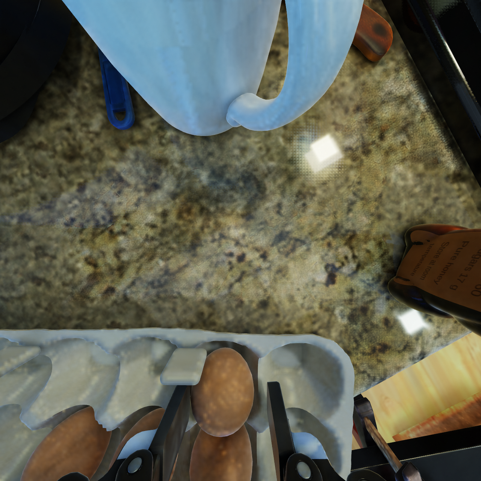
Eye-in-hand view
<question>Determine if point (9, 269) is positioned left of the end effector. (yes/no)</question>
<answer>yes</answer>
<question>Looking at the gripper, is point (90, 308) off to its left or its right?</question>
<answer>left</answer>
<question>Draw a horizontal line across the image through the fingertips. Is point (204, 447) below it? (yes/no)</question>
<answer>yes</answer>
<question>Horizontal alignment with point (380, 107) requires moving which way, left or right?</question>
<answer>right</answer>
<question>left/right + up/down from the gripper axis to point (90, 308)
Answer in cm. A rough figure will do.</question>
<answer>left by 11; up by 4</answer>
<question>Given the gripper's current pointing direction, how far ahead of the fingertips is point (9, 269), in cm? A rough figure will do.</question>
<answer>3</answer>
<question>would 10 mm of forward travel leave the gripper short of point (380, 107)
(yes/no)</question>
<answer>yes</answer>
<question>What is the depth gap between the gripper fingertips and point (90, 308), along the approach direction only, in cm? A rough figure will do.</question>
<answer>3</answer>
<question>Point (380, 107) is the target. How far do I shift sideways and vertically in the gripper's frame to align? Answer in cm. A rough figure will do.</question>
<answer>right by 11; up by 19</answer>
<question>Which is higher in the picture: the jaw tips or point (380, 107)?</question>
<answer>point (380, 107)</answer>
